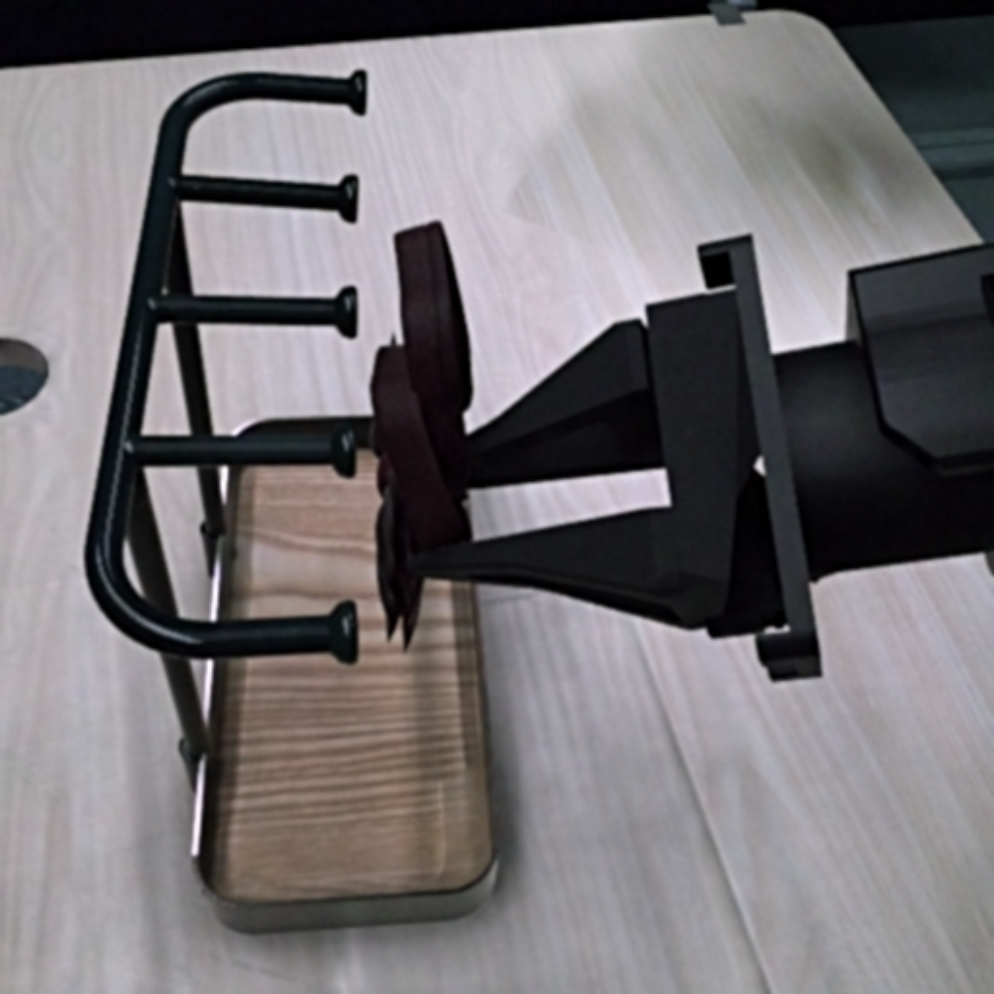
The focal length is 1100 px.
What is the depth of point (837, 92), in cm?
68.0
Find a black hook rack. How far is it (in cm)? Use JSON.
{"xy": [294, 746], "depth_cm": 39.5}
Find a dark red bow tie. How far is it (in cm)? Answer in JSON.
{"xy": [426, 445], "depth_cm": 26.8}
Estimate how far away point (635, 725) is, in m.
0.42
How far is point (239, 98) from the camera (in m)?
0.32
